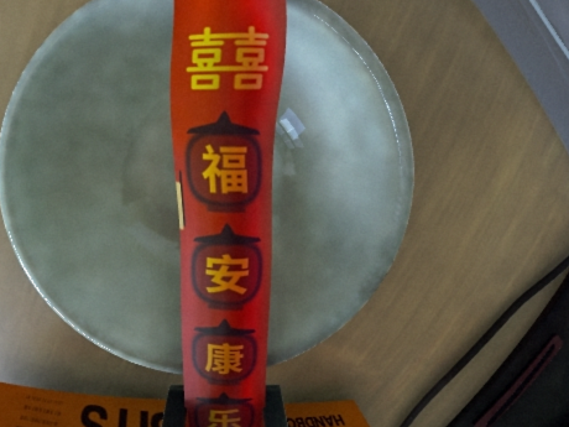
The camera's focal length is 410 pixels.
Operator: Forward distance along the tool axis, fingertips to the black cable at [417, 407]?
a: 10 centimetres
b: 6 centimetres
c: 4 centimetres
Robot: b
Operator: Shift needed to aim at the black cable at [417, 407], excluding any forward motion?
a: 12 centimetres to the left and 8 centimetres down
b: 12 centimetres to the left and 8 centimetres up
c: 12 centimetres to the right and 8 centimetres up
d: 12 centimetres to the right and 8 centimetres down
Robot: d
